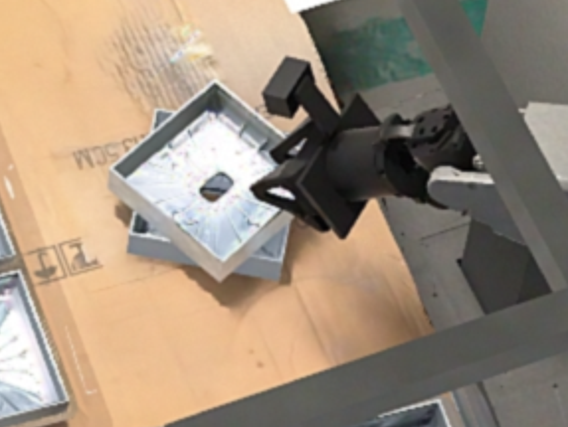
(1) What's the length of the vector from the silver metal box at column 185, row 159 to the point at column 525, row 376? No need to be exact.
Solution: 0.6 metres.
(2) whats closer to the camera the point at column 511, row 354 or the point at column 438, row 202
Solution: The point at column 511, row 354.
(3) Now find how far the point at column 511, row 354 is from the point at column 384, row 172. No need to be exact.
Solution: 1.1 metres.
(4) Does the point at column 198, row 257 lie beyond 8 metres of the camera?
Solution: No.
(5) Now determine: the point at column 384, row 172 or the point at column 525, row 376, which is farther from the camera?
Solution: The point at column 525, row 376.
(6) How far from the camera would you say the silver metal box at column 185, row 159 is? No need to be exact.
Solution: 3.8 metres.
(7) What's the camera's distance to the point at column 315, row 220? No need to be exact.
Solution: 3.6 metres.
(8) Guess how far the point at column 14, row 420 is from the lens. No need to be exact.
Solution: 3.6 metres.
